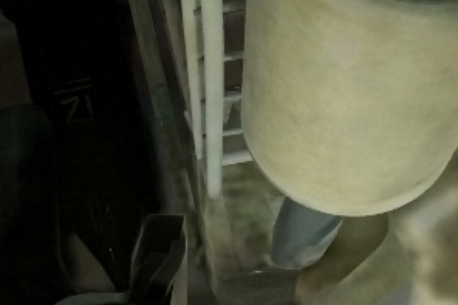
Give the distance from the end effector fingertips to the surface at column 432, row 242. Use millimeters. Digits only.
129
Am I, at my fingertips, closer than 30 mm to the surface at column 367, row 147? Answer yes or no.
No.
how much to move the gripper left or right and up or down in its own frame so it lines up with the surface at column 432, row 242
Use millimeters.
right by 34, down by 52
